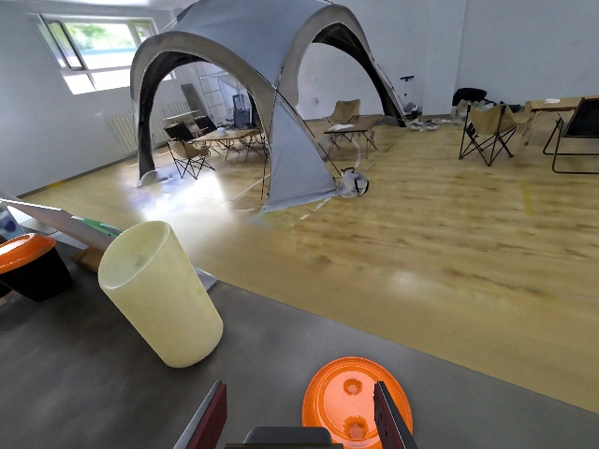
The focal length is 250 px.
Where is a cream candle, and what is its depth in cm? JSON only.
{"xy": [153, 265], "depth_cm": 21.4}
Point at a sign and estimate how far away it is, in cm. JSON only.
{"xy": [95, 251], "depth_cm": 48.6}
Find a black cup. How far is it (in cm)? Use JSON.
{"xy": [51, 272], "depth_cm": 40.8}
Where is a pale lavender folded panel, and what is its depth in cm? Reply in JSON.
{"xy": [107, 230], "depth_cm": 27.9}
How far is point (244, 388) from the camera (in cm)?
24.7
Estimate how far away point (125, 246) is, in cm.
25.0
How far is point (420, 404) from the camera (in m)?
0.213
